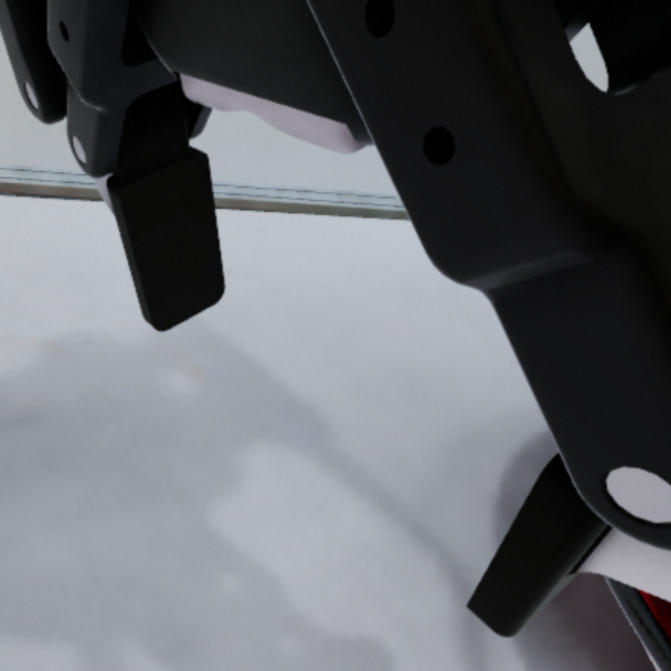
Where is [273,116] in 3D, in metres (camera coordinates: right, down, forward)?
(-0.009, -0.023, 0.061)

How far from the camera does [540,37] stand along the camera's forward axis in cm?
3.7

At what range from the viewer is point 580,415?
1.85 inches

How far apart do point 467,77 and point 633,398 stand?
0.96 inches

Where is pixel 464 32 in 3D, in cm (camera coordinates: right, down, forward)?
(0.6, -1.7, 3.6)

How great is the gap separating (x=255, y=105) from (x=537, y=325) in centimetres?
3.9

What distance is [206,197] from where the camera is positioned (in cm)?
11.8

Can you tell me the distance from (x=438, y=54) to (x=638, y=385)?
0.025m

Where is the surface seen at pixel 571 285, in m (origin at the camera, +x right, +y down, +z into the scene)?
(0.014, -0.003, 0.043)

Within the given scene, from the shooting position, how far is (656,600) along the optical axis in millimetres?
158

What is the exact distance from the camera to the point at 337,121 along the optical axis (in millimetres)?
55

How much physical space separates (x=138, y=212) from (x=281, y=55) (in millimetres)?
62

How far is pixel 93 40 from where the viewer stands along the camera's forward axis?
0.224ft

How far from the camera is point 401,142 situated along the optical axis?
42 millimetres

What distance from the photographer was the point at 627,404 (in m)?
0.044

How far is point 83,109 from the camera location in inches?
3.45
